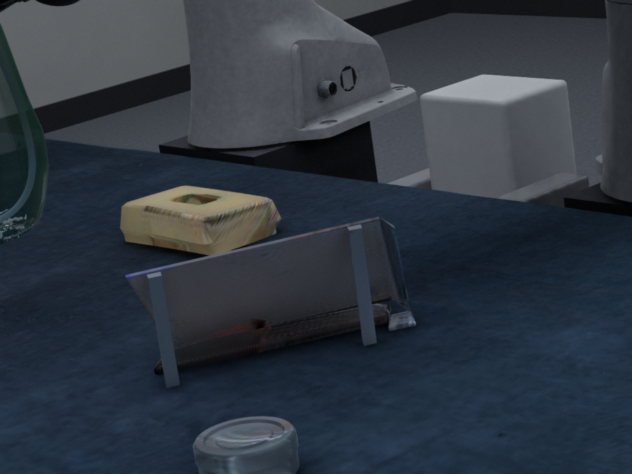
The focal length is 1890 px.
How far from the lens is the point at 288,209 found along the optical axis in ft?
4.800

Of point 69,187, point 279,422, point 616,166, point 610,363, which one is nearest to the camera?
point 279,422

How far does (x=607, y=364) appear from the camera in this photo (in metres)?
1.044

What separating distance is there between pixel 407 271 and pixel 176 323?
0.201 m

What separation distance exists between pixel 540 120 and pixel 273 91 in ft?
0.825

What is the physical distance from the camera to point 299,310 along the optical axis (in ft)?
3.777

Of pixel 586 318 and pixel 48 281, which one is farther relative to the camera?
pixel 48 281

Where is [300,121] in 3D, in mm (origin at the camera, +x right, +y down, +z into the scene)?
(-14, -103, 1684)

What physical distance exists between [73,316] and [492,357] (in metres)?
0.326

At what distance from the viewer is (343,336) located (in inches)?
45.39

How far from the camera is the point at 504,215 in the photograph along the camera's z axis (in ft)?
4.464

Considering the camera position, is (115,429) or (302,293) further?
(302,293)

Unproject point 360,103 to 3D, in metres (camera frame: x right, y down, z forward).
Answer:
(0.041, -0.124, 1.753)

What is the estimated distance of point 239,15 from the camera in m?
1.671

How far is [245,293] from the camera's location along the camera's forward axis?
1125 millimetres

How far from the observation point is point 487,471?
92.6cm

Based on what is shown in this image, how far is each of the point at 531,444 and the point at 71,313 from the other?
0.430 meters
